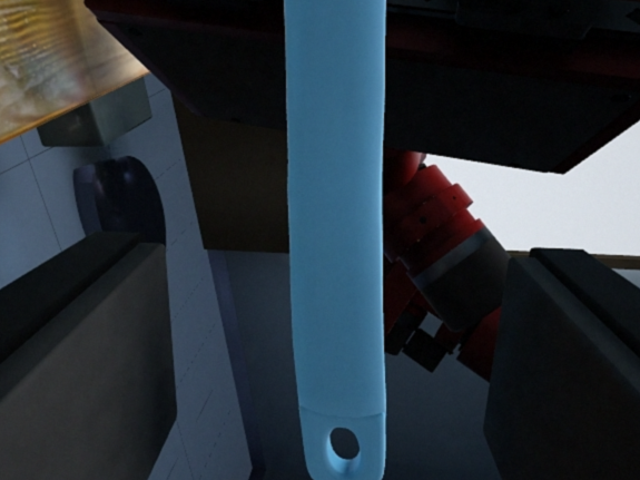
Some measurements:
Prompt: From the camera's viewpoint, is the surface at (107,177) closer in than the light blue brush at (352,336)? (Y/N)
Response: N.

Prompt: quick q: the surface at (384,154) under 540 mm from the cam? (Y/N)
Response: Y.

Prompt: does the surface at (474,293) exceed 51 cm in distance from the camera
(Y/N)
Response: N.

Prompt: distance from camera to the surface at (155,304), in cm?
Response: 6.2 cm.

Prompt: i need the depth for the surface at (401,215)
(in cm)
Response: 30.3 cm.

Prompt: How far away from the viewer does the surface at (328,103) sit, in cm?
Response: 6.7 cm.

